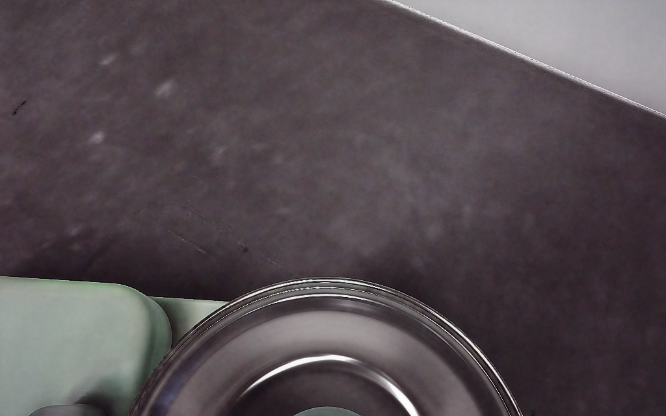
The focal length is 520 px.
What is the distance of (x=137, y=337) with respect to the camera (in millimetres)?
264

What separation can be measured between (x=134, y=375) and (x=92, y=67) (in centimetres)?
30.5

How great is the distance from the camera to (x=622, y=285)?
0.380 m

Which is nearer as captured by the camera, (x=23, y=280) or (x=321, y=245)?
(x=23, y=280)

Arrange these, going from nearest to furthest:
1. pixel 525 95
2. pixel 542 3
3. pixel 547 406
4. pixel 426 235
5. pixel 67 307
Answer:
pixel 67 307, pixel 547 406, pixel 426 235, pixel 542 3, pixel 525 95

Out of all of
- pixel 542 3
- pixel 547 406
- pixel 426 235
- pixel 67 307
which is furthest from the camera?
pixel 542 3

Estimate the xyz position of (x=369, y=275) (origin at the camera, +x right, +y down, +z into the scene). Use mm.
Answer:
(27, 49, 377)

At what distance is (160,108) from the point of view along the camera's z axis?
17.17 inches

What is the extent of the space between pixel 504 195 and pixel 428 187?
0.060 m

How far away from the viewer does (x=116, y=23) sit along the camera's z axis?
476 mm

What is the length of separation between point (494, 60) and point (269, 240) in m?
0.265

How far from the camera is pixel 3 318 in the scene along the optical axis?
26.5cm

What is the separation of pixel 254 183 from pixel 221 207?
0.105 ft

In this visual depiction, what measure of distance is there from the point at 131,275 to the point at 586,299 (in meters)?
0.327

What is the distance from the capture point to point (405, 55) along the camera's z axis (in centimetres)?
47.2

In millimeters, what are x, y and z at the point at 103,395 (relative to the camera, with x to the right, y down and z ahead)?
(-110, 90, 250)

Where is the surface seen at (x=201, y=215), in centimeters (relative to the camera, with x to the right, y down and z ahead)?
(-9.9, 0.6, 39.3)

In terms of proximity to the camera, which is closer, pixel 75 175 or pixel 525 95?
pixel 75 175

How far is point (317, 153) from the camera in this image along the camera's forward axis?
16.61 inches

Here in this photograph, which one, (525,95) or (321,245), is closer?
(321,245)

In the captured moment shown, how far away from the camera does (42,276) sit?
368 millimetres

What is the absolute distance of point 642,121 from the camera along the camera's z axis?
0.448 metres

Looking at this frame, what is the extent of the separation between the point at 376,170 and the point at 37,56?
12.36 inches
